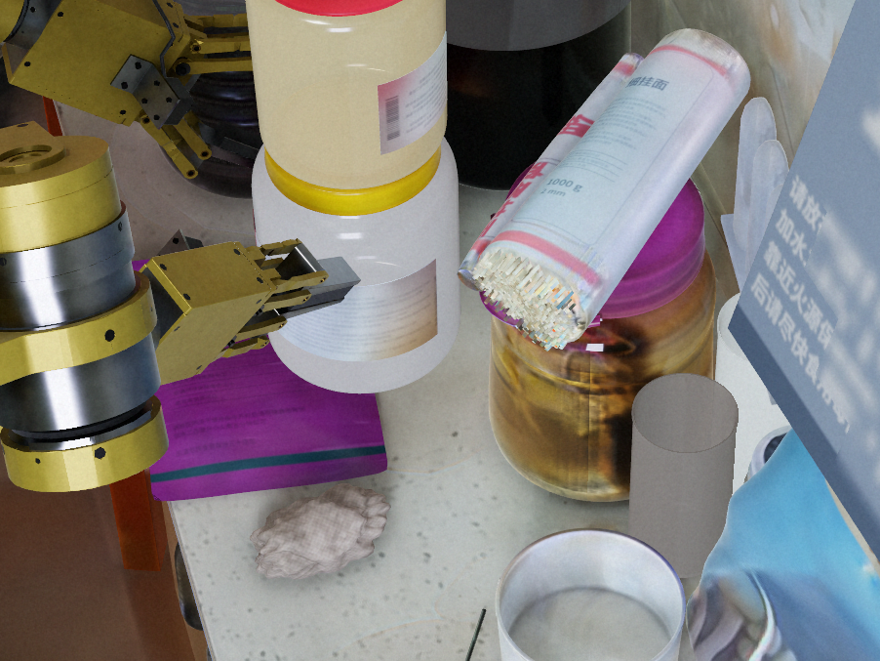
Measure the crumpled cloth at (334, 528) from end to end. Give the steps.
Real span ≈ 9.7 cm
Edge pixels: (255, 558), (390, 508)
Apparent span = √((390 - 255)² + (558 - 508)²) = 144 px
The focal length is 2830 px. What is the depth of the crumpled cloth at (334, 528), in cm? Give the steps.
Distance = focal length × real span / apparent span = 2830 × 9.7 / 144 = 190.6 cm
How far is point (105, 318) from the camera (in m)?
1.222
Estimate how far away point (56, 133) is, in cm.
243.1
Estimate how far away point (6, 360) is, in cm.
121.4
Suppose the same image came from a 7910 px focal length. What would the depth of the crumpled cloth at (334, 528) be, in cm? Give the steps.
Distance = focal length × real span / apparent span = 7910 × 9.7 / 144 = 532.8 cm
